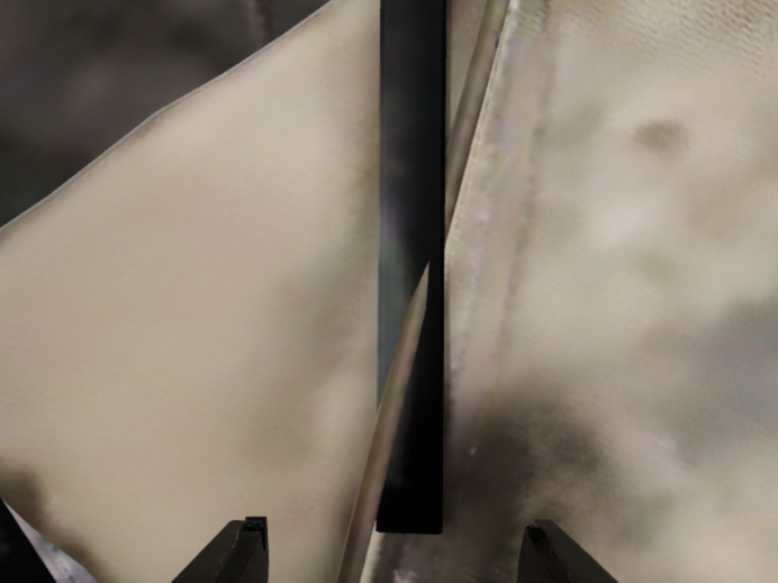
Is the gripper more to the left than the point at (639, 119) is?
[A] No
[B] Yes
[B] Yes
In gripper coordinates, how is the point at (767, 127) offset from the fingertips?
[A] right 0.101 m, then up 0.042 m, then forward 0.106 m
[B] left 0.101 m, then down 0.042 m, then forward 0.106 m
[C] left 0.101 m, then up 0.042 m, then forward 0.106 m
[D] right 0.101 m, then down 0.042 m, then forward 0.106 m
[A] right 0.101 m, then up 0.042 m, then forward 0.106 m
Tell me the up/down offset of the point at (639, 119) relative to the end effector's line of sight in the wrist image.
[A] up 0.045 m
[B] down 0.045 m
[A] up 0.045 m
